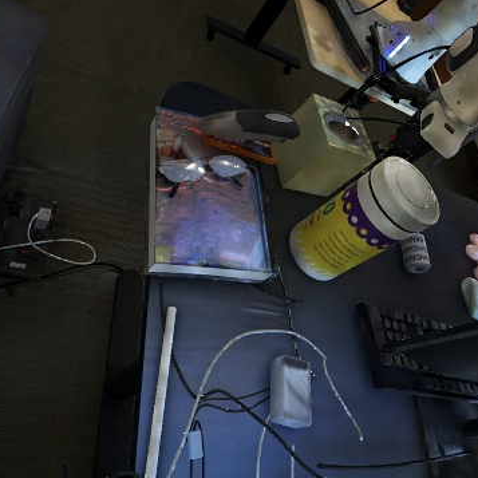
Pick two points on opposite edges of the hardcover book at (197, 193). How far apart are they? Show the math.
Real size ≈ 17.2 cm
Endpoints: (146, 193), (266, 195)
Apparent size = √((266 − 146)² + (195 − 193)²) = 120 px
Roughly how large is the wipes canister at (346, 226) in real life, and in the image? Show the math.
Real size ≈ 22.5 cm
Endpoints: (293, 257), (427, 181)
Apparent size = √((427 − 293)² + (257 − 181)²) = 154 px
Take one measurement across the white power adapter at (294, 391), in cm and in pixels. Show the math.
Real size ≈ 4.9 cm
Endpoints: (270, 391), (310, 391)
Apparent size = 310 − 270 = 40 px
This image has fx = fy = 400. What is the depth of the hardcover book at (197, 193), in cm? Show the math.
Distance = focal length × real size ÷ apparent size = 400 × 17.2 ÷ 120 = 57.3 cm
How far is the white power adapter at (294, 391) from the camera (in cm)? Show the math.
Distance = focal length × real size ÷ apparent size = 400 × 4.9 ÷ 40 = 49.0 cm
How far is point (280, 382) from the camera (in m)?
0.484
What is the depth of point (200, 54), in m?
1.993
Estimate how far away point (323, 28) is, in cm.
111.2
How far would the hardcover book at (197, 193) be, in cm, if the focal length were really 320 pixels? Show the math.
Distance = focal length × real size ÷ apparent size = 320 × 17.2 ÷ 120 = 45.9 cm
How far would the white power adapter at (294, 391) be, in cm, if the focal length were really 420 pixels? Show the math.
Distance = focal length × real size ÷ apparent size = 420 × 4.9 ÷ 40 = 51.5 cm
